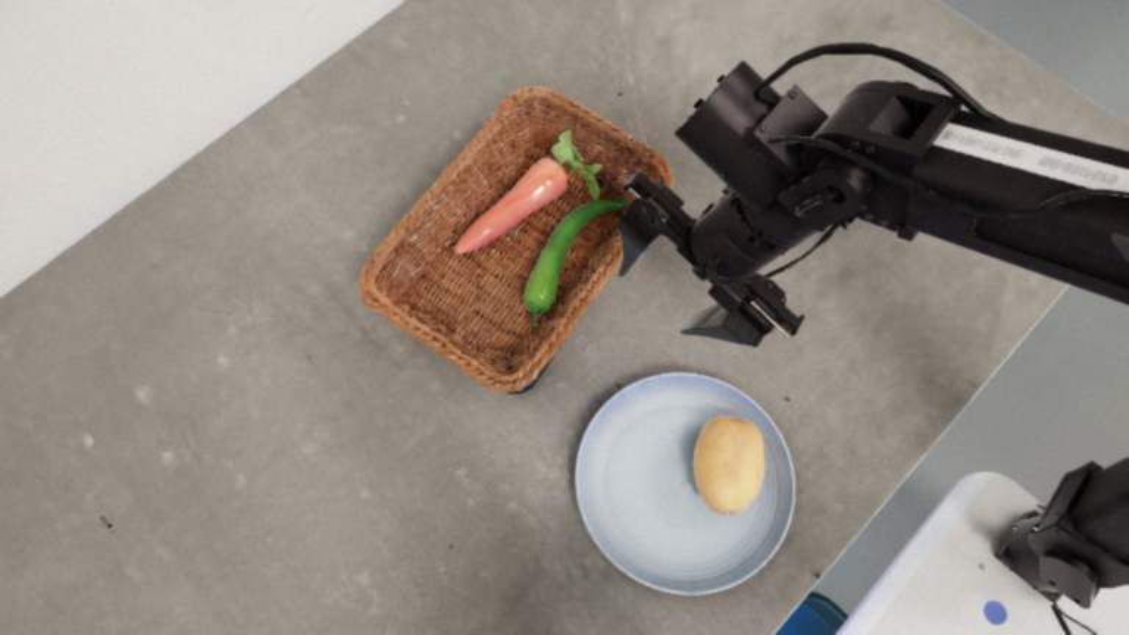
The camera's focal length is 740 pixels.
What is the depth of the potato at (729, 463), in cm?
63.5
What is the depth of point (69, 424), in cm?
71.5
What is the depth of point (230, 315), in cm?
75.2
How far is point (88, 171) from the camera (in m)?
0.739
